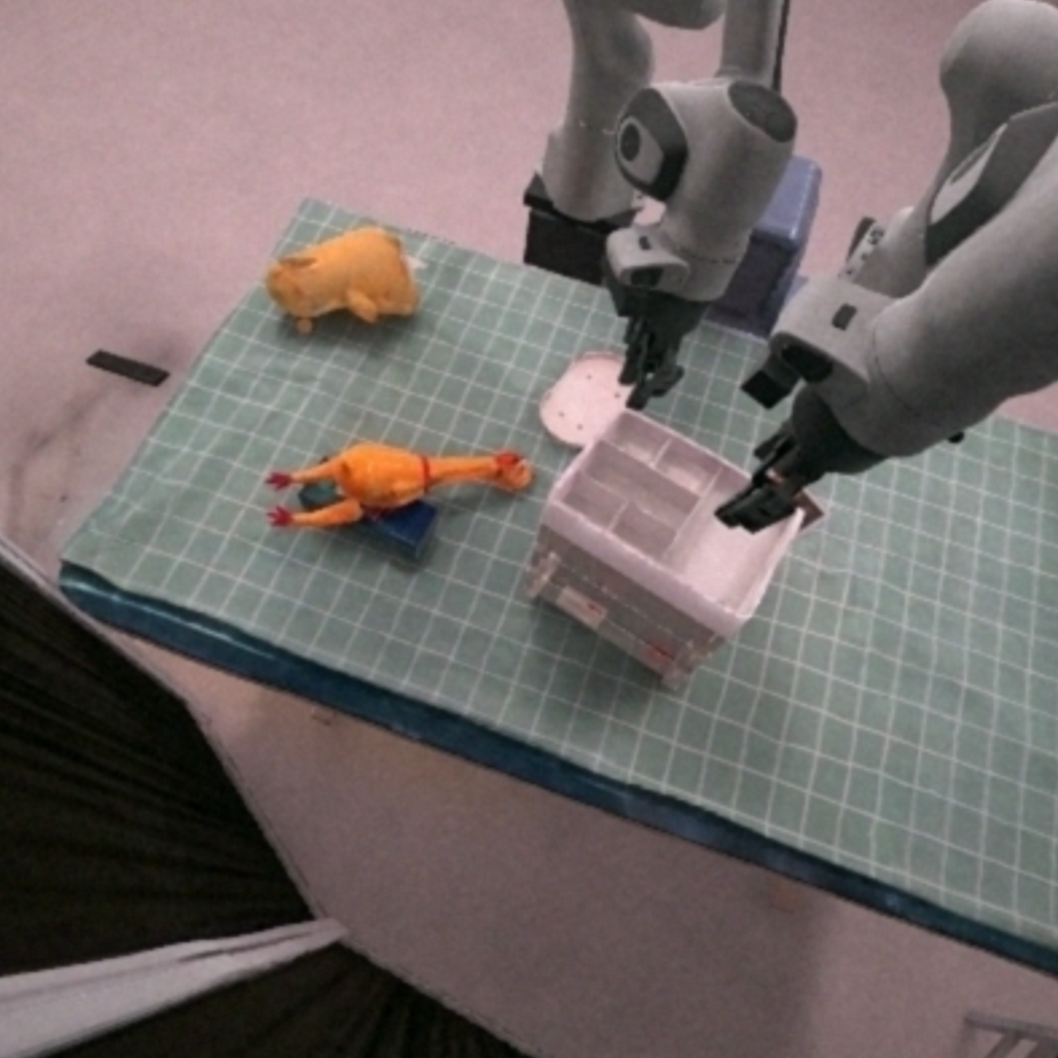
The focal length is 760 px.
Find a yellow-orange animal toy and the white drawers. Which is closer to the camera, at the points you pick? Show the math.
Yellow-orange animal toy: pixel (361, 256), depth ≈ 100.7 cm
White drawers: pixel (675, 589), depth ≈ 70.4 cm
Depths: 70.4 < 100.7
Answer: white drawers
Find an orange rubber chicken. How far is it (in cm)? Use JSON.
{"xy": [366, 468], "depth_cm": 88.1}
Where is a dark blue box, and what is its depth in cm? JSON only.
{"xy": [396, 524], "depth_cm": 92.2}
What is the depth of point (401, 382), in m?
1.053
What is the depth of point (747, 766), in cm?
85.8
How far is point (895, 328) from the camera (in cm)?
44.3
